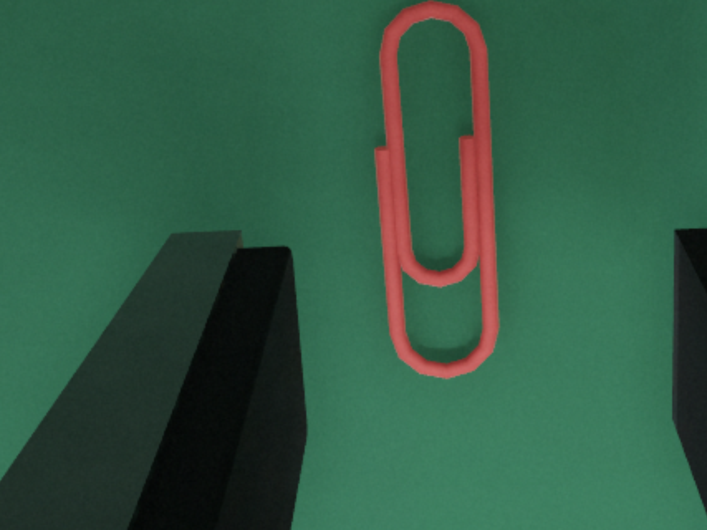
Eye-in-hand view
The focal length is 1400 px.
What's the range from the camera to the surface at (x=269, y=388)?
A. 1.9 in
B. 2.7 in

B

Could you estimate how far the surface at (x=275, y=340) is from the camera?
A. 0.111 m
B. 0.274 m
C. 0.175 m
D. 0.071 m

D

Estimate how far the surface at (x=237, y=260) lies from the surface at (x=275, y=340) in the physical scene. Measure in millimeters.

8 mm

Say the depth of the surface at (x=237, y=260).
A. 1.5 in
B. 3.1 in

B

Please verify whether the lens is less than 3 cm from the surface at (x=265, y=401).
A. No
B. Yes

A

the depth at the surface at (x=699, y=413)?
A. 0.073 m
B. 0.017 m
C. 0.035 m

A

